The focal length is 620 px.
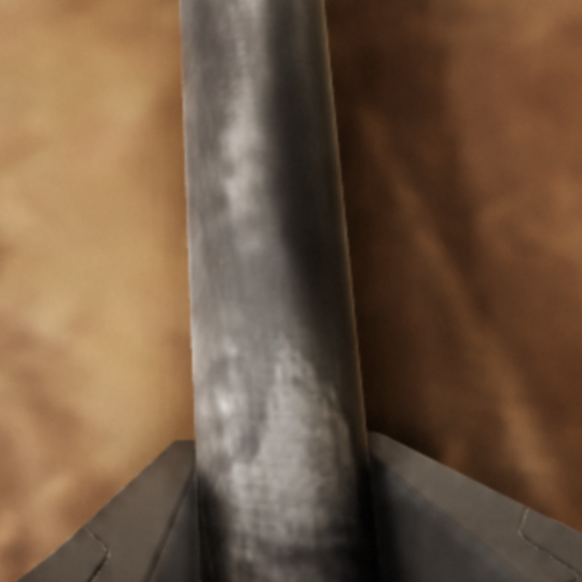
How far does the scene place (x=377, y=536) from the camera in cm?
9.5

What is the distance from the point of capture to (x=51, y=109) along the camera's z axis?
0.117 m

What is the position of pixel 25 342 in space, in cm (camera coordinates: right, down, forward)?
(-4.9, 1.0, 10.9)

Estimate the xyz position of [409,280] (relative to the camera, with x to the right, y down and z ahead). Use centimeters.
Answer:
(2.1, -0.2, 11.9)

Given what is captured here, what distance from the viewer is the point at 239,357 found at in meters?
0.088

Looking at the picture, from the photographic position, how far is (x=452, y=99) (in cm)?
12.7

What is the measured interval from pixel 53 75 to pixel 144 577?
0.322 feet

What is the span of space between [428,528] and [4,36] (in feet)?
0.384

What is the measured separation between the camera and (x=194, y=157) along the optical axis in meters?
0.099

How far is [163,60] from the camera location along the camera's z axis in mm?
122

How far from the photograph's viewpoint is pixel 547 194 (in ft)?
0.411

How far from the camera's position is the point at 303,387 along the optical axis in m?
0.087

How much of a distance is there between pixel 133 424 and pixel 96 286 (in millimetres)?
26

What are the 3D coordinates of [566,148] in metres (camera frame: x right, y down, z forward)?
(0.052, -0.027, 0.128)

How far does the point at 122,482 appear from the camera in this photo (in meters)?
0.107
